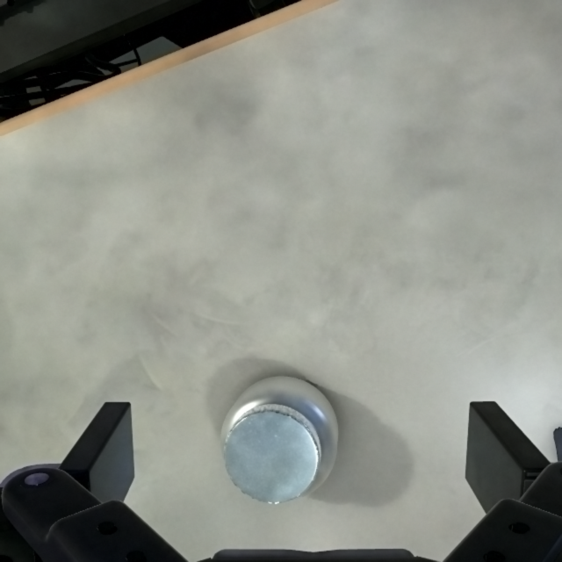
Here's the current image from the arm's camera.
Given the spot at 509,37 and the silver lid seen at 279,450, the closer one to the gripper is the silver lid seen at 279,450.
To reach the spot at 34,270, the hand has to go left.
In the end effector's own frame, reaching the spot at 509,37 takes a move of 15 cm to the right, 15 cm up and 28 cm forward.
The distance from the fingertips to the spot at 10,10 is 43 cm.
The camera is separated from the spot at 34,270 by 47 cm.
